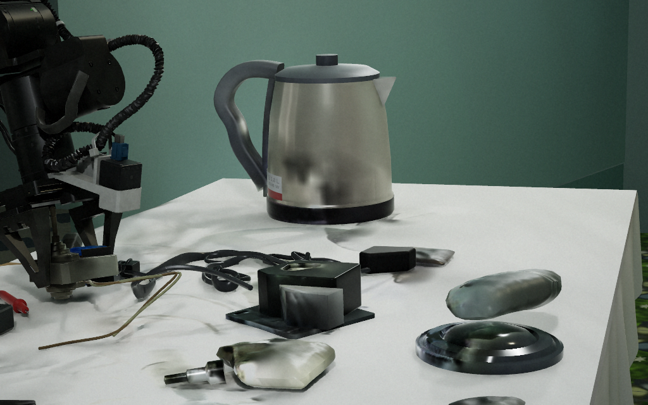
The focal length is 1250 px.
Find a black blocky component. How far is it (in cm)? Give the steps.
Location: (335, 291)
Edge pixels: (225, 317), (361, 283)
Span in the image = √((361 - 225)² + (317 - 283)²) = 140 px
True span ≈ 13.0 cm
Distance from the camera = focal length × true span / span in the image = 1250 × 13.0 / 140 = 116.1 cm
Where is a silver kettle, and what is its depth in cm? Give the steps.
Location: (329, 150)
Edge pixels: (226, 130), (387, 130)
Span in the image = 387 - 226 = 161 px
True span ≈ 21.6 cm
Distance from the camera = focal length × true span / span in the image = 1250 × 21.6 / 161 = 167.7 cm
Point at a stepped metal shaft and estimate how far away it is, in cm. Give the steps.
Location: (206, 373)
Edge pixels: (163, 380), (225, 370)
Span in the image = √((225 - 163)² + (380 - 370)²) = 63 px
True span ≈ 4.9 cm
Distance from the camera = focal length × true span / span in the image = 1250 × 4.9 / 63 = 97.2 cm
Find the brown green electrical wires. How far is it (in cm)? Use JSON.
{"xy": [114, 334], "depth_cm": 108.8}
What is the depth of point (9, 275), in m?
1.346
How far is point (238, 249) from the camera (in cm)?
144.7
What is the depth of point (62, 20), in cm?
182.2
